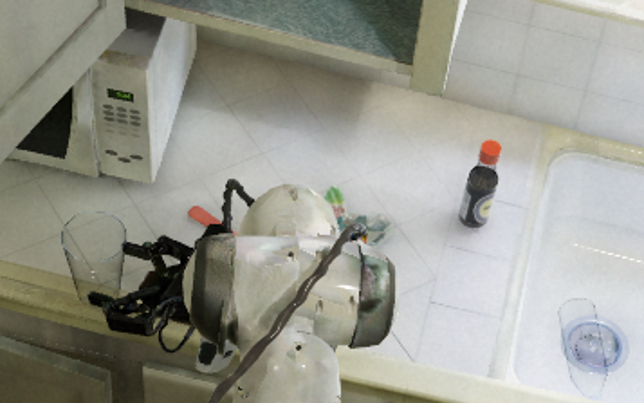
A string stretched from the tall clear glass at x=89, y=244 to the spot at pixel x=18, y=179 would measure 0.21 metres.
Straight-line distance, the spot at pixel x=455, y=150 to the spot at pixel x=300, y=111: 0.25 metres.
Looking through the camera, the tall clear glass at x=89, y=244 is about 2.16 metres away.
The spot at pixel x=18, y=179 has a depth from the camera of 2.31 metres.
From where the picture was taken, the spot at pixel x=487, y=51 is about 2.37 metres away.
